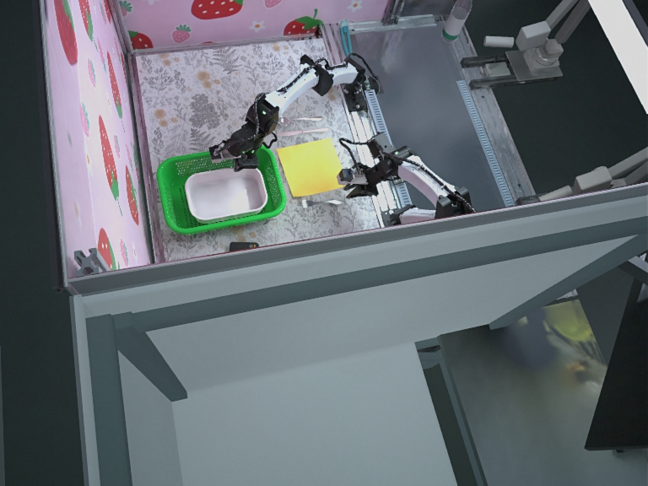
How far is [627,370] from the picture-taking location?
1181 mm

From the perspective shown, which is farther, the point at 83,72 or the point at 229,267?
the point at 83,72

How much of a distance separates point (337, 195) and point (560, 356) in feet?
2.92

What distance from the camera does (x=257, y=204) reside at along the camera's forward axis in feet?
5.89

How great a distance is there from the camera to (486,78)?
82.90 inches

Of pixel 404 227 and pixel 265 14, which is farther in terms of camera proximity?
pixel 265 14

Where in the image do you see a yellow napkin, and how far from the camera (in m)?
(316, 174), 1.876 m

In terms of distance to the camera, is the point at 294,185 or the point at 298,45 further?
the point at 298,45

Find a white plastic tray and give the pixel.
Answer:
(213, 187)

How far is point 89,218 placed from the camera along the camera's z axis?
0.89 meters

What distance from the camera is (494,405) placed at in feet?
5.44

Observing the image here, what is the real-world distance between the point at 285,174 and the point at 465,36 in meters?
1.00

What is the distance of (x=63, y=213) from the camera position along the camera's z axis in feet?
2.36

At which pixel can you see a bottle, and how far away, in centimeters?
(456,20), 206.9 centimeters

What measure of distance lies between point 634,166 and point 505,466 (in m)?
0.98

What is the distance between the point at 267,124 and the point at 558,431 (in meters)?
1.26

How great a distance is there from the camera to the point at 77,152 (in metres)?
0.89

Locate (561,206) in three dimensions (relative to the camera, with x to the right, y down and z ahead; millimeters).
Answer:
(370, -57, 852)

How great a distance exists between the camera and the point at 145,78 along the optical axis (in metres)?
1.93

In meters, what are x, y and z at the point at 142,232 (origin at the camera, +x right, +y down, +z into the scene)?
(-0.547, -0.032, 1.644)
